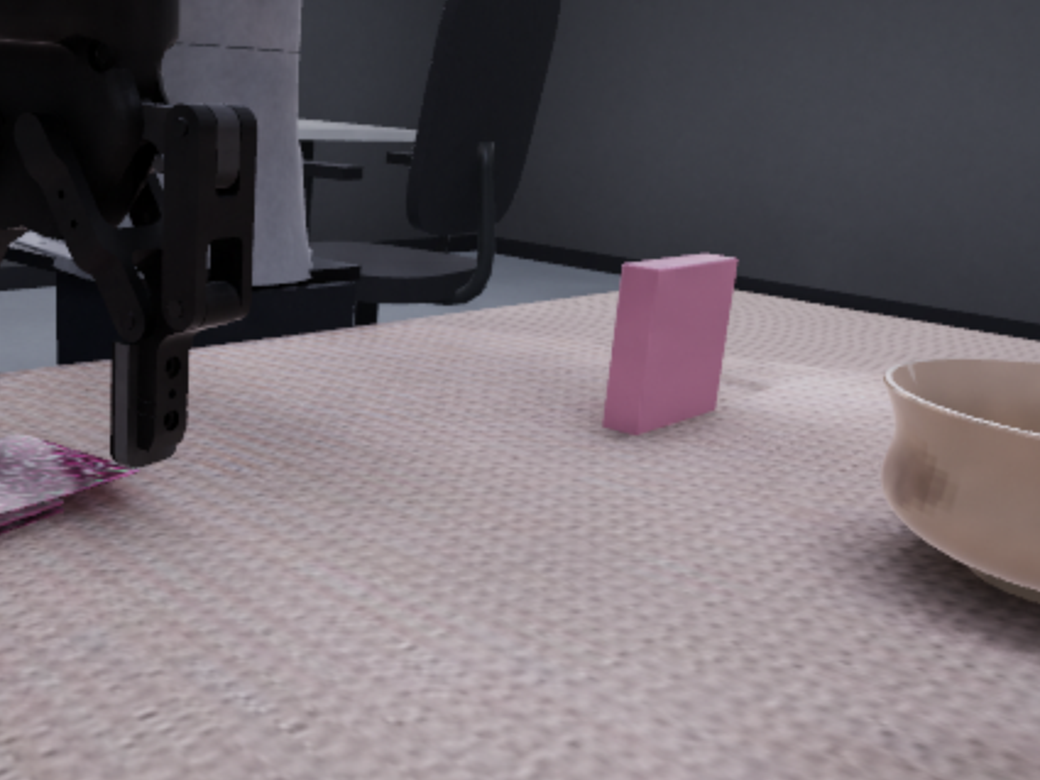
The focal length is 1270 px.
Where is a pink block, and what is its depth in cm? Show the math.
Location: (674, 380)
Endpoints: (659, 427), (680, 256)
Size in the image = √((680 - 659)² + (427 - 256)²) = 172 px
Real size ≈ 6.9 cm
Distance from the camera = focal length · real size / size in the image = 1270 · 6.9 / 172 = 50.9 cm
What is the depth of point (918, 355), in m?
0.718
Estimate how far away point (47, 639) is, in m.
0.295
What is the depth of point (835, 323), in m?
0.806
